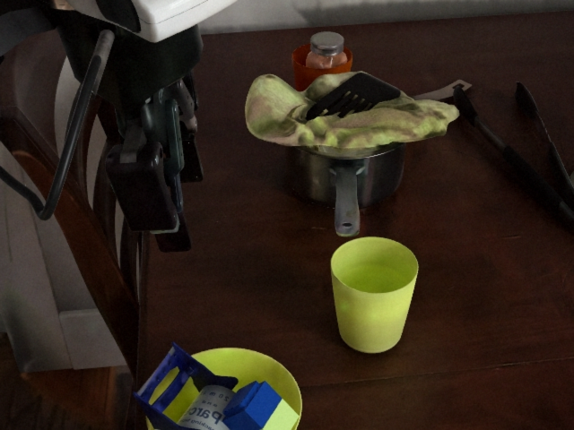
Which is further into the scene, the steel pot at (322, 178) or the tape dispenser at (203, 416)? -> steel pot
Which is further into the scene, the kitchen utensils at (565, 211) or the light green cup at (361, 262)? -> kitchen utensils
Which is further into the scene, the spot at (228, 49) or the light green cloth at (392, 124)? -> spot at (228, 49)
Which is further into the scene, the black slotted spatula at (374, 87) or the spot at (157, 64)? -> black slotted spatula at (374, 87)
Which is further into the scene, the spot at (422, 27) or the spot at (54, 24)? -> spot at (422, 27)
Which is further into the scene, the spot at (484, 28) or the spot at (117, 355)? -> spot at (117, 355)
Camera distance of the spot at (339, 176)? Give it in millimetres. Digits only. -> 815
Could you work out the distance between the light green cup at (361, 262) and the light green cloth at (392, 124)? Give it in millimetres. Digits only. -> 179
